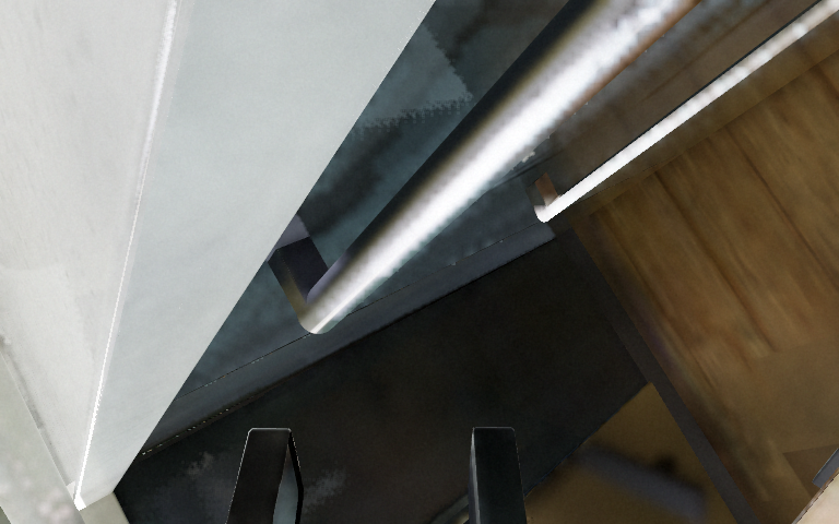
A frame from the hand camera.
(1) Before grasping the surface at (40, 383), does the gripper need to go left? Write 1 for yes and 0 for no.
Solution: 1
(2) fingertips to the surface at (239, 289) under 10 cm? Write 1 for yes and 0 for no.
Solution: 1
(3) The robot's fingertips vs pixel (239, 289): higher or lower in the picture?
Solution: lower
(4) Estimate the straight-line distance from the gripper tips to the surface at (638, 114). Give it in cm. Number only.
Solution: 31.8
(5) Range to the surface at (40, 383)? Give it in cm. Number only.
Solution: 32.3
